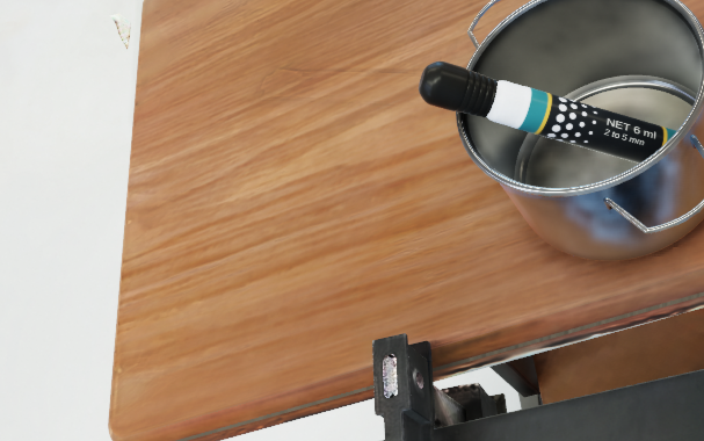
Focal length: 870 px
please estimate depth for the spot at column 548, row 369
Report lengths in centimeters. Answer: around 109.3 cm
What is the distance between the spot at column 209, row 397 and the spot at column 249, row 245, measured point to point, in centimeters? Answer: around 8.4 cm
Give me the depth of the spot at column 202, row 238. Report lengths in centimeters. Answer: around 49.0 cm
